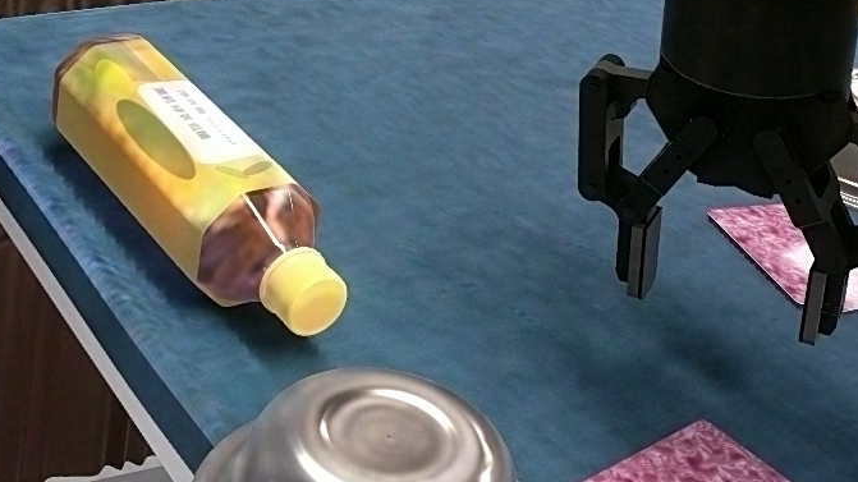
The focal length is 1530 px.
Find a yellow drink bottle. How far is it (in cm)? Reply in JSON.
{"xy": [140, 96], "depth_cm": 71.2}
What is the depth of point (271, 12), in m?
0.966
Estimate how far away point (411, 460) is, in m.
0.540
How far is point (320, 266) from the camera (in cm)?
63.5
